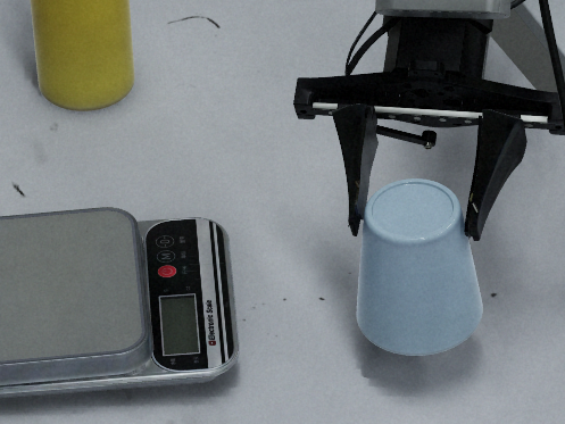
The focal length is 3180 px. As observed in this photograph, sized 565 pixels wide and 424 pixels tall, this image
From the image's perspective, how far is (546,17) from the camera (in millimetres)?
1548

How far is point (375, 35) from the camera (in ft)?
6.211

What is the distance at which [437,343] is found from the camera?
6.055ft

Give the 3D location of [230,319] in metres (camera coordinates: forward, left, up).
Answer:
(1.901, 0.031, -0.065)

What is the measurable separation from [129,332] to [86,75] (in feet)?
0.862

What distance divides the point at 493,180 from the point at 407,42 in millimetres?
96

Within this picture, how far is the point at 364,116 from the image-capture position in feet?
6.038

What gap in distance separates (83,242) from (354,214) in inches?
7.76

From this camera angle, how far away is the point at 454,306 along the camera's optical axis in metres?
1.837

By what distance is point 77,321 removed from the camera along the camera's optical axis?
1881 mm

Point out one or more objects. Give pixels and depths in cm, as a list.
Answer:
- yellow squeeze bottle (89, 24): 205.1 cm
- light blue cup (406, 309): 183.1 cm
- silver electronic scale (13, 307): 189.3 cm

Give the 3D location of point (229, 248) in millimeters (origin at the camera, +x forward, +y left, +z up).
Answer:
(1955, 33, -22)

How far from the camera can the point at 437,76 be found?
1835mm

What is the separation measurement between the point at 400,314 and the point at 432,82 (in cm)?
13.5

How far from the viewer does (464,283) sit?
1837mm
